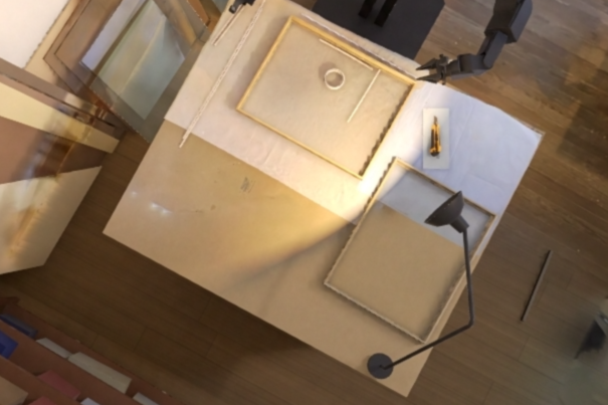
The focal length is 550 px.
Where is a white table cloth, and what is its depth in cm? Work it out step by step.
Pixel: (508, 149)
Endpoints: (391, 129), (511, 194)
Apparent size = √((511 - 391)² + (194 - 129)²) = 136 px
Physical size ≈ 54.8 cm
Depth = focal length × physical size / apparent size = 550 × 54.8 / 136 = 221.6 cm
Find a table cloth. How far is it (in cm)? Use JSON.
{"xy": [267, 27], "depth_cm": 232.1}
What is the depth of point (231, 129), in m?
2.286
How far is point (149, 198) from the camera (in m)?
2.268
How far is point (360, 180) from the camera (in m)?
2.256
